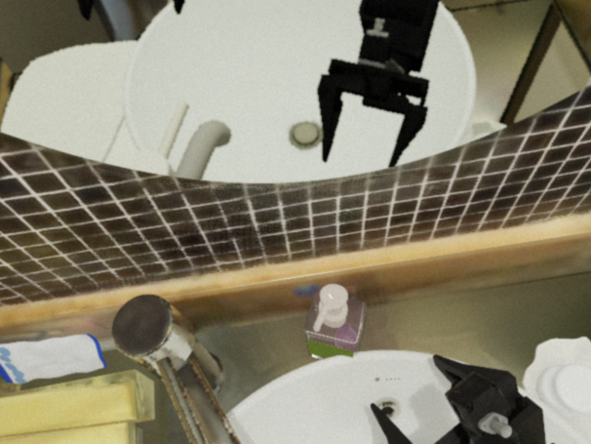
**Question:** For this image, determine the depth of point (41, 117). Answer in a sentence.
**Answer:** In camera coordinates, point (41, 117) has a depth of 10.8 inches.

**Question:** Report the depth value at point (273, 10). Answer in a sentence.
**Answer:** The camera depth at point (273, 10) is 9.2 inches.

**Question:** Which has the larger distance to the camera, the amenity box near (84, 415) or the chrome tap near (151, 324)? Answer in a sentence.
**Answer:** Of the amenity box near (84, 415) and the chrome tap near (151, 324), the more distant from the viewpoint is the amenity box.

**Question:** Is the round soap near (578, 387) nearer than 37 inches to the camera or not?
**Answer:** yes

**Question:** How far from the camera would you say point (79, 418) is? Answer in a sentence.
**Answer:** Point (79, 418) has a depth from the camera of 18.7 inches.

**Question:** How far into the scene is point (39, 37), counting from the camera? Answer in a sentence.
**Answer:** Relative to the camera, point (39, 37) sits at a depth of 9.1 inches.

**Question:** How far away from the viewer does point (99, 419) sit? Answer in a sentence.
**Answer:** Seen from the camera, point (99, 419) lies at a depth of 18.6 inches.

